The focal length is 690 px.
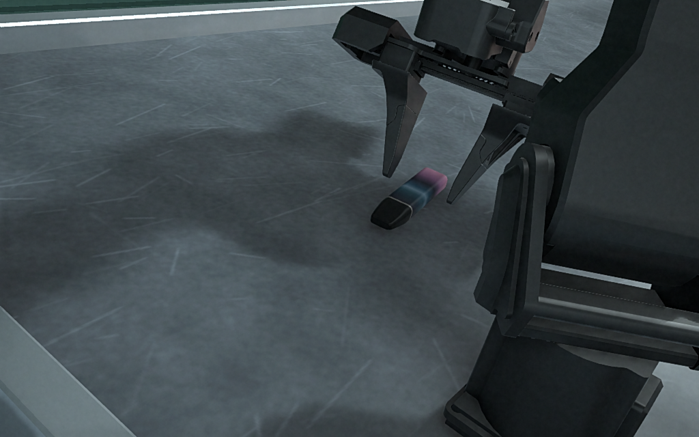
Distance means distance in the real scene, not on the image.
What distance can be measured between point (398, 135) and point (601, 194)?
0.240m

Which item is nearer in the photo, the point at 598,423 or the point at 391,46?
the point at 598,423

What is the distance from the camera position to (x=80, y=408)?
0.794 feet

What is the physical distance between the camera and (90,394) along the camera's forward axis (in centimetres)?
24.9

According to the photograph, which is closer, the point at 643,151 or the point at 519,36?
the point at 643,151

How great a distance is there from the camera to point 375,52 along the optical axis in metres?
0.493

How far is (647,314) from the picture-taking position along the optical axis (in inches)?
10.06

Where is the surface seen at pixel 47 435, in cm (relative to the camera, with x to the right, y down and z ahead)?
(-10.0, 7.2, 23.0)

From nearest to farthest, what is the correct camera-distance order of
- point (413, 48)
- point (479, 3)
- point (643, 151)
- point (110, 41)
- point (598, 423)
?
1. point (643, 151)
2. point (598, 423)
3. point (479, 3)
4. point (413, 48)
5. point (110, 41)

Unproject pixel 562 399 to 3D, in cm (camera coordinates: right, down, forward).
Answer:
(8.3, 7.1, 27.1)

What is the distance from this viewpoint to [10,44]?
54.9 centimetres

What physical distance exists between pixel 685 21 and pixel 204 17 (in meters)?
0.539

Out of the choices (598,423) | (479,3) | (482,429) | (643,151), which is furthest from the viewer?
(479,3)

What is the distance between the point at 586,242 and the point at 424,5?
8.09 inches

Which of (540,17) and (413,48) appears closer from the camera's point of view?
(540,17)

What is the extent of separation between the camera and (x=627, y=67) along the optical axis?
246mm

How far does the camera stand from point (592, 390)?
0.873 ft

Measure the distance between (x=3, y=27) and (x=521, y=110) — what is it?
399 millimetres

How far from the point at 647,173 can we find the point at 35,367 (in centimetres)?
23.4

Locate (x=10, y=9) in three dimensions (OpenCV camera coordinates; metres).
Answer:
(-0.995, -0.614, 2.032)

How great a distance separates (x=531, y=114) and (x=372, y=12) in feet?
0.426

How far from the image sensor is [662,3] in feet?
0.794

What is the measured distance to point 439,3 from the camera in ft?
1.312
